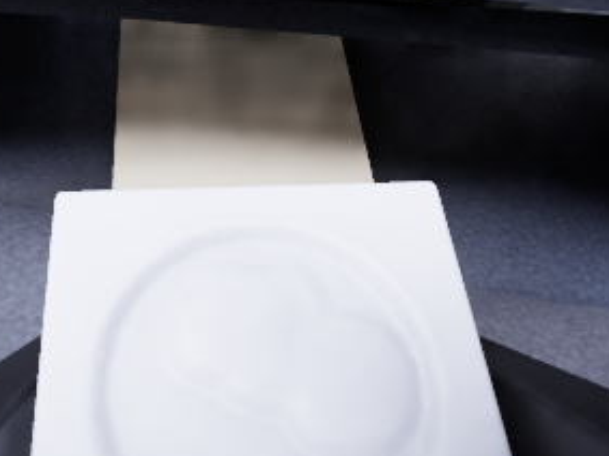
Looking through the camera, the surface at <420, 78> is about 10.4 in away.
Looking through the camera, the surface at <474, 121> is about 10.2 in away.
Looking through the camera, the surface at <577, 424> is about 3.0 in away.
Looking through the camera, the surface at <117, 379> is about 3.1 in away.
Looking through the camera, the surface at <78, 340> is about 3.1 in away.
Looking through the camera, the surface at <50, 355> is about 3.0 in away.
